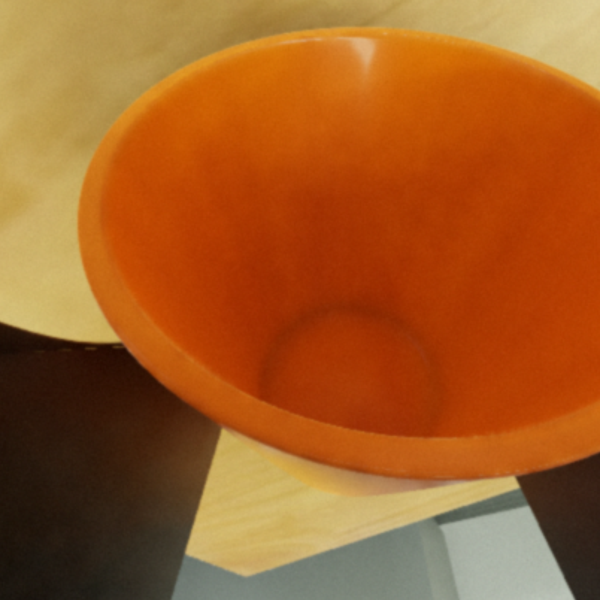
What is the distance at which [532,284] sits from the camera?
0.252 feet

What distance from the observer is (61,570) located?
46 mm

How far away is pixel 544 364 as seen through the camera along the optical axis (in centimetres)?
6.6

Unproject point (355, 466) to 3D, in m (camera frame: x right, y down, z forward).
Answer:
(0.004, 0.012, 0.032)

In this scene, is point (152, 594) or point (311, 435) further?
point (152, 594)

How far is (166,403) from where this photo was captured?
0.222ft

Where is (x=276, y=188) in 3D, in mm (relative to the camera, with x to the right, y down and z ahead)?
(-5, -26, 92)

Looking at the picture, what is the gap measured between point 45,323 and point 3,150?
75 mm

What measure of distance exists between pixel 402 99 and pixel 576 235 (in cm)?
4.2

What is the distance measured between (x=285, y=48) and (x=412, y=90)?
0.089 ft

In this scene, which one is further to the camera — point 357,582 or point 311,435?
point 357,582

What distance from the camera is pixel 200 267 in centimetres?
8.0

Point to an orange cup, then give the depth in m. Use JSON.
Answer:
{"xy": [372, 330], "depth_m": 0.128}

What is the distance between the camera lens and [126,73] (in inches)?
4.11

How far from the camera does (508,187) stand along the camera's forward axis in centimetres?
7.7

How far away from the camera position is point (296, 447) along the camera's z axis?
0.108ft

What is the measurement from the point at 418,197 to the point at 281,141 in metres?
0.04

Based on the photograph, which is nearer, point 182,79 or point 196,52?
point 182,79
